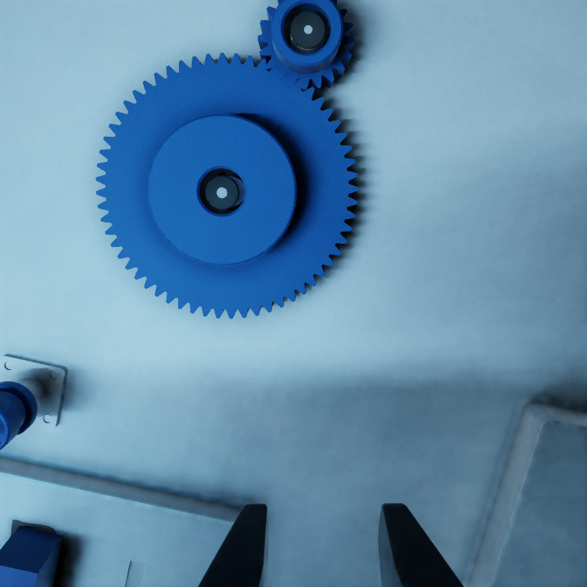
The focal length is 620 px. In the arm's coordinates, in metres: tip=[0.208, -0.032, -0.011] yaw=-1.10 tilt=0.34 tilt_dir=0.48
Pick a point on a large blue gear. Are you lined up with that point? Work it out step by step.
Large blue gear: at (202, 266)
Spot straight below the gripper: (313, 407)
Error right in the picture ≈ -0.027 m
Error up in the picture ≈ 0.041 m
Picture right, in the arm's axes = (cos(yaw), sin(yaw)) = (cos(-1.10), sin(-1.10)) = (0.454, -0.891)
Picture up, in the arm's axes = (-sin(yaw), cos(yaw)) = (0.891, 0.454)
Move = error right * picture right + error up * picture up = -0.027 * (0.454, -0.891) + 0.041 * (0.891, 0.454) = (0.024, 0.043) m
Goal = tip + move = (0.208, -0.032) + (0.024, 0.043) = (0.232, 0.011) m
Length of the move = sqrt(0.024^2 + 0.043^2) = 0.049 m
Lined up (within 0.02 m)? 0.049 >= 0.02, so no
